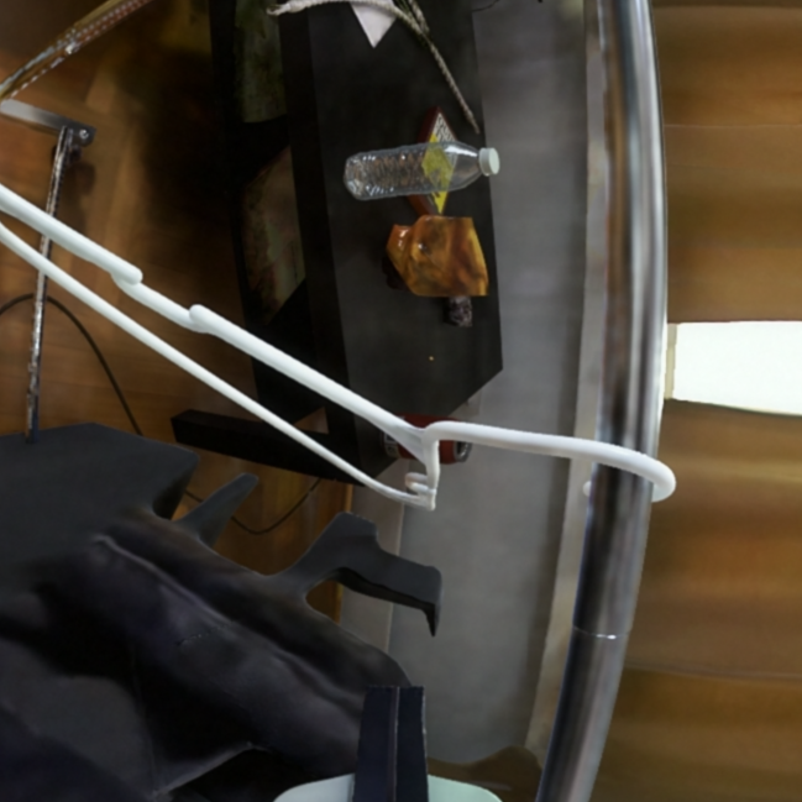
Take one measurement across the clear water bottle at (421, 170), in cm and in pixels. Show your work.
True size: about 6.2 cm
Opposite edges: (418, 143), (424, 193)
Size in the image = sqrt((424 - 418)^2 + (193 - 143)^2) = 50 px
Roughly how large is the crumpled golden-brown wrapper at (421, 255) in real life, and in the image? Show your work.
True size: about 13.1 cm
Opposite edges: (388, 255), (482, 255)
Size in the image = 482 - 388 = 94 px
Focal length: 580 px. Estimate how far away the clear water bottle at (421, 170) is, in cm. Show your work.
Distance = focal length * true size / size in the image = 580 * 6.2 / 50 = 71.9 cm
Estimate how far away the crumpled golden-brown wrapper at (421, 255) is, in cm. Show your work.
Distance = focal length * true size / size in the image = 580 * 13.1 / 94 = 80.8 cm
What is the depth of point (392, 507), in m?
1.434
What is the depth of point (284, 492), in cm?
126.7
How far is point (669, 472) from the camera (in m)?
0.176
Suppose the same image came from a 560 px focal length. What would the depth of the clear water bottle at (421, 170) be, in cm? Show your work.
Distance = focal length * true size / size in the image = 560 * 6.2 / 50 = 69.4 cm
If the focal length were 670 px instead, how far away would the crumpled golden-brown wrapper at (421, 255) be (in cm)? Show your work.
Distance = focal length * true size / size in the image = 670 * 13.1 / 94 = 93.4 cm
